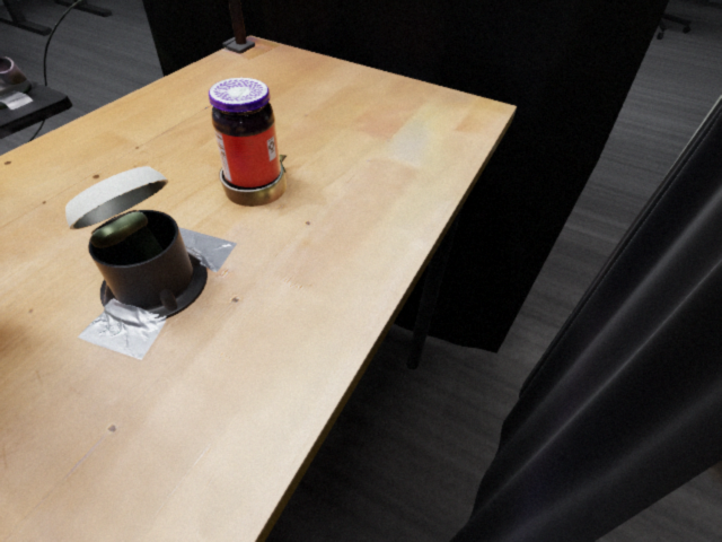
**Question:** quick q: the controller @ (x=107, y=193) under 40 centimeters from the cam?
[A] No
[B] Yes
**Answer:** B

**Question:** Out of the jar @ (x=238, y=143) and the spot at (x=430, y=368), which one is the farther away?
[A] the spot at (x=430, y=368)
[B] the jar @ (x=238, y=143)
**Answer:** A

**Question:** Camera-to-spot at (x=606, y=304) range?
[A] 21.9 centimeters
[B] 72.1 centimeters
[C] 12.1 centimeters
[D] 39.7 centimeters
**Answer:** B

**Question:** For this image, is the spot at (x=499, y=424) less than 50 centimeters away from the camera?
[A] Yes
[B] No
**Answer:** B

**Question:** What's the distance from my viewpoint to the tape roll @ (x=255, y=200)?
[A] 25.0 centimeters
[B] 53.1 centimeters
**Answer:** B

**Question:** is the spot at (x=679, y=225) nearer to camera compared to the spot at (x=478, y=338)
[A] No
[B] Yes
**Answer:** B

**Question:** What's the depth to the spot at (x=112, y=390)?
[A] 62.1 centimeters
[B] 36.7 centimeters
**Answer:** B

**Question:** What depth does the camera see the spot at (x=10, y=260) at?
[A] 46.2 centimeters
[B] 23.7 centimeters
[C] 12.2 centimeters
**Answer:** A

